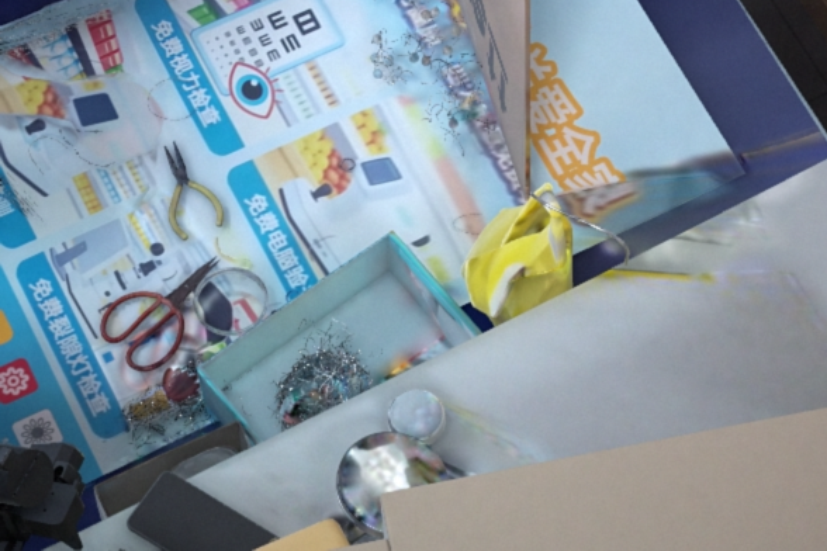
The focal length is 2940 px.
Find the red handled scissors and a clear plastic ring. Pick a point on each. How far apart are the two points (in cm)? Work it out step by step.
Red handled scissors: at (203, 270), depth ≈ 344.8 cm
Clear plastic ring: at (218, 311), depth ≈ 342.7 cm
Offset in the image plane ≈ 5.1 cm
Depth offset = 344.8 - 342.7 = 2.1 cm
Total distance = √(offset in the image plane² + depth offset²) = √(5.1² + 2.1²) = 5.5 cm
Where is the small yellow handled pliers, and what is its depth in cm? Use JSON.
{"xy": [180, 179], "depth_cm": 350.4}
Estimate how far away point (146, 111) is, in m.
3.559
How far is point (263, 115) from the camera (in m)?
3.558
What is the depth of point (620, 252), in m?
3.479
